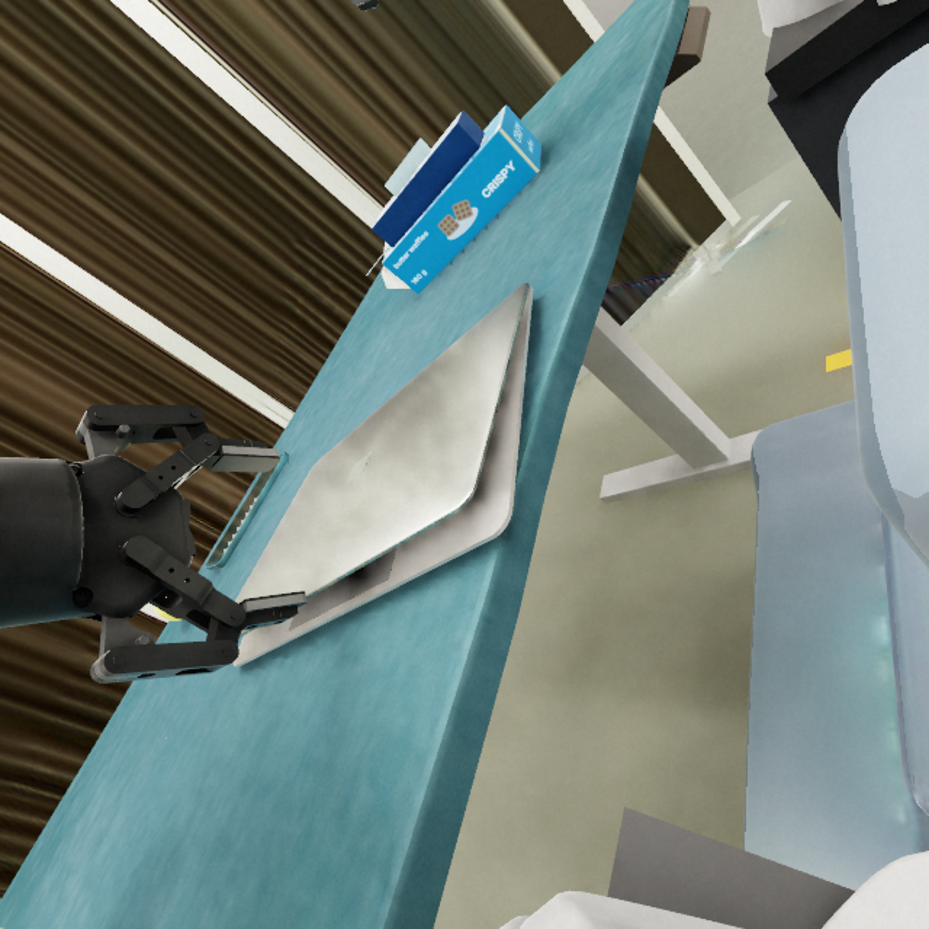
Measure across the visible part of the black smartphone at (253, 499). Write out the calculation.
Real size ≈ 18.0 cm
Endpoints: (212, 570), (283, 451)
Size in the image = √((283 − 212)² + (570 − 451)²) = 139 px
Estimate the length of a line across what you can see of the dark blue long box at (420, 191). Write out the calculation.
Real size ≈ 16.4 cm
Endpoints: (382, 239), (475, 123)
Size in the image = √((475 − 382)² + (239 − 123)²) = 149 px
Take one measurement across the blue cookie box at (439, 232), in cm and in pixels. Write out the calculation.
Real size ≈ 23.8 cm
Endpoints: (391, 288), (528, 130)
Size in the image = √((528 − 391)² + (288 − 130)²) = 209 px
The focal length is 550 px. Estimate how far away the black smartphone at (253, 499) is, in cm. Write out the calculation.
Distance from the camera = focal length × real size / size in the image = 550 × 18.0 / 139 = 71.2 cm
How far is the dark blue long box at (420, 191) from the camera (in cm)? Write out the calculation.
Distance from the camera = focal length × real size / size in the image = 550 × 16.4 / 149 = 60.5 cm
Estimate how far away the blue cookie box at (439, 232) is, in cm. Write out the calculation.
Distance from the camera = focal length × real size / size in the image = 550 × 23.8 / 209 = 62.6 cm
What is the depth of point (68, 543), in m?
0.233
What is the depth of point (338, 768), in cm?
25.4
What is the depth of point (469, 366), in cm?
35.3
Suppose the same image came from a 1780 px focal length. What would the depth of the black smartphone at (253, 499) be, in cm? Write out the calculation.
Distance from the camera = focal length × real size / size in the image = 1780 × 18.0 / 139 = 230.5 cm
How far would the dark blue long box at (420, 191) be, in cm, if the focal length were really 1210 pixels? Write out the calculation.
Distance from the camera = focal length × real size / size in the image = 1210 × 16.4 / 149 = 133.2 cm
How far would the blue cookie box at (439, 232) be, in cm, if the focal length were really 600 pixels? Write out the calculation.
Distance from the camera = focal length × real size / size in the image = 600 × 23.8 / 209 = 68.3 cm
